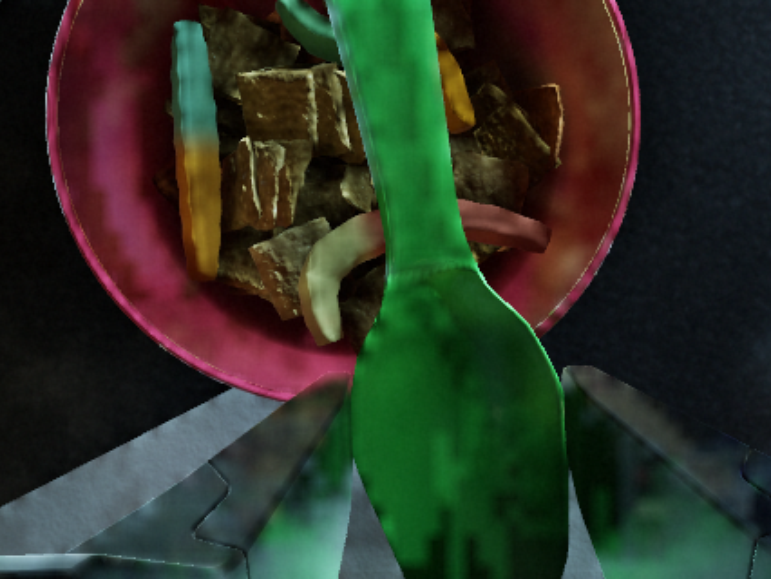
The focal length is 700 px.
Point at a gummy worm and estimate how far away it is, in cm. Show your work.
Location: (207, 234)
Edges: (189, 19), (204, 281)
Size in the image = √((204 − 189)² + (281 − 19)²) = 262 px
True size ≈ 6.0 cm
Depth = focal length × true size / size in the image = 700 × 6.0 / 262 = 16.0 cm
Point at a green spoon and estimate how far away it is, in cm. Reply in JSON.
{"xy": [498, 503], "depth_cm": 10.9}
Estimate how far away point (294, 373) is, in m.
0.155
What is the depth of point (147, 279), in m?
0.154
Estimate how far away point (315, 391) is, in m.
0.098
